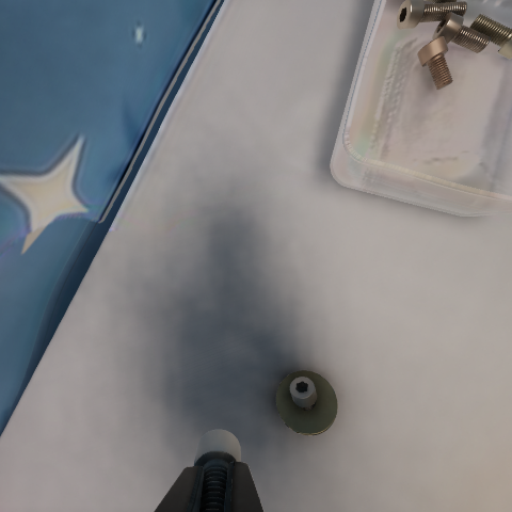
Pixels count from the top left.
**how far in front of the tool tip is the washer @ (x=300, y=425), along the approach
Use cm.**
6.5 cm

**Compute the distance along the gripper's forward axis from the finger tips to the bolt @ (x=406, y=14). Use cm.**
10.3 cm

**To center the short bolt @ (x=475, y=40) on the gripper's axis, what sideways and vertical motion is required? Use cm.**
13.6 cm right and 16.8 cm up

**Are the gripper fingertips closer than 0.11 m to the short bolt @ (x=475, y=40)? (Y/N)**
N

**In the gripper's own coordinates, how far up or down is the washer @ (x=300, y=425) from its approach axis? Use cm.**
3.5 cm down

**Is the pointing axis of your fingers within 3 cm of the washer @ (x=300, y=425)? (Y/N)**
N

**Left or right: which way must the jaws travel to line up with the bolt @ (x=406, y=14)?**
right

